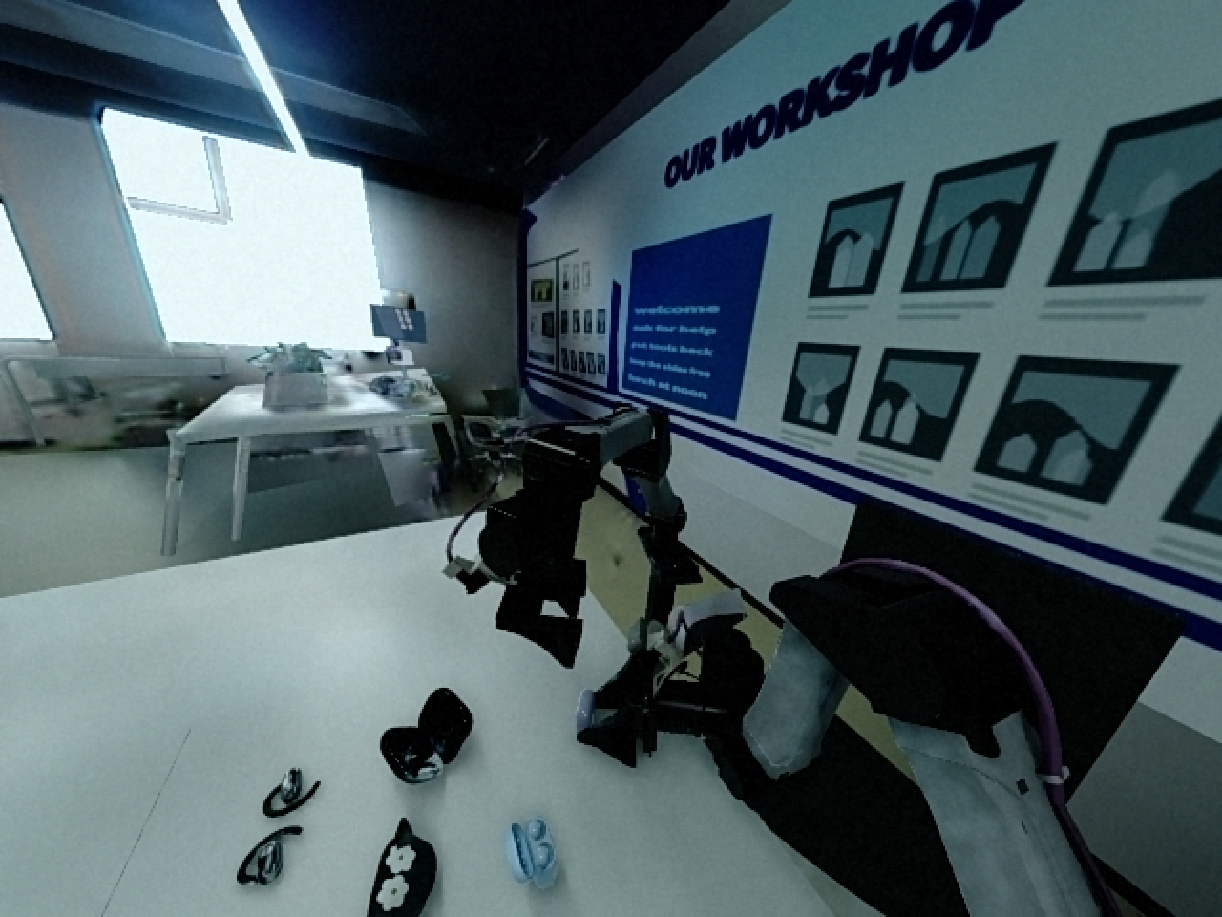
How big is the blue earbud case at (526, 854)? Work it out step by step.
Physical size ≈ 4.5 cm
Opposite edges: (508, 859), (555, 848)
Size in pixels = √((555 - 508)² + (859 - 848)²) = 48 px
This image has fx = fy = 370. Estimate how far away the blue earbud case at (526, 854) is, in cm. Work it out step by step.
Distance = focal length × physical size / size in pixels = 370 × 4.5 / 48 = 34.7 cm
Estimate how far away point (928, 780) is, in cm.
23.1
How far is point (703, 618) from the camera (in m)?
0.828
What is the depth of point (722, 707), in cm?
44.6
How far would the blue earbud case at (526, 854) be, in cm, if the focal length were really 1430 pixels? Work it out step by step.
Distance = focal length × physical size / size in pixels = 1430 × 4.5 / 48 = 134.1 cm
